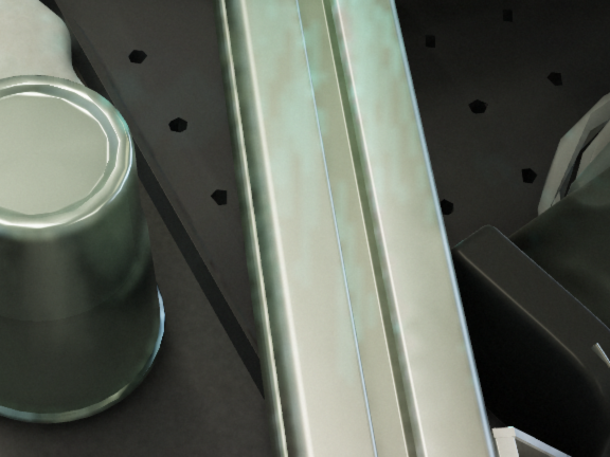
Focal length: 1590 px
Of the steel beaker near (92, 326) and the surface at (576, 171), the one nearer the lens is the steel beaker near (92, 326).
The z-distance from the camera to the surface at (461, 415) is thirteen inches.
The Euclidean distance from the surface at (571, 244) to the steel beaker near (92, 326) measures four inches.
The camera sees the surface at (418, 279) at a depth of thirteen inches.
